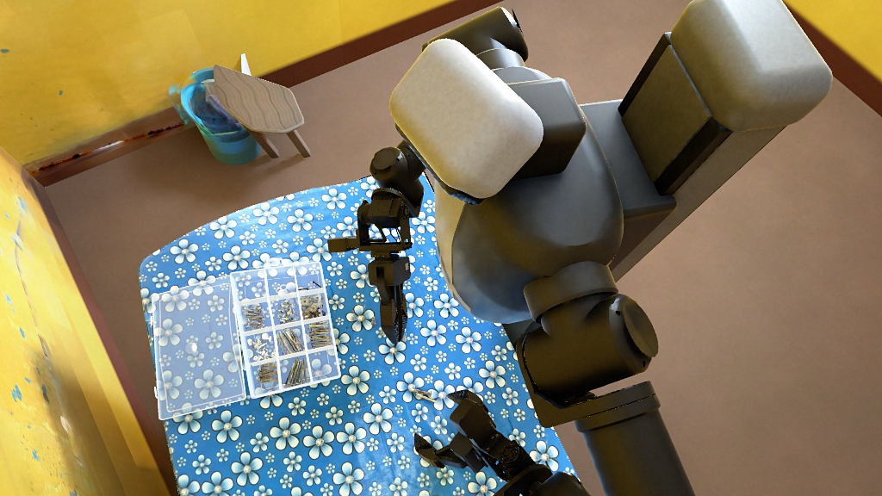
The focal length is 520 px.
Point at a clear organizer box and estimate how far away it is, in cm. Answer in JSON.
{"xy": [193, 375], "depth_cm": 106.8}
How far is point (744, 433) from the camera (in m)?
1.880
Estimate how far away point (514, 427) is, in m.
1.102
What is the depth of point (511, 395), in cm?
113.1
